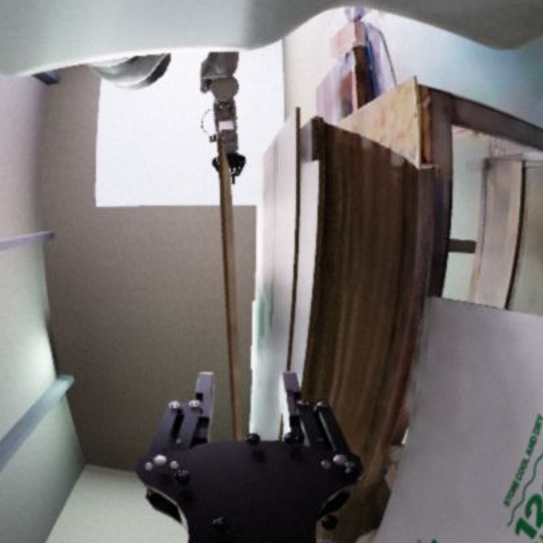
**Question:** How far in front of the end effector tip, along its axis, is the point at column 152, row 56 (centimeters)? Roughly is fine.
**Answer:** 17

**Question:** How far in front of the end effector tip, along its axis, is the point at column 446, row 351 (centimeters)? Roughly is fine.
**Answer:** 11

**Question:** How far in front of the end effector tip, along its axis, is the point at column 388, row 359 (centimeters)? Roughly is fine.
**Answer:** 20

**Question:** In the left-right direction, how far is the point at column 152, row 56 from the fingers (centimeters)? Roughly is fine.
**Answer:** left: 9

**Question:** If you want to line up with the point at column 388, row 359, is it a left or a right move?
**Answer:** right

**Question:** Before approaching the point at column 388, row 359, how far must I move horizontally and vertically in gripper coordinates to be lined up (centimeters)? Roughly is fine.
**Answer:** right: 21, then down: 15

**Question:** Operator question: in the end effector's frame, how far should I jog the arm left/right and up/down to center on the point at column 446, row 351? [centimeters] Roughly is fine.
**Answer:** right: 24, then down: 8

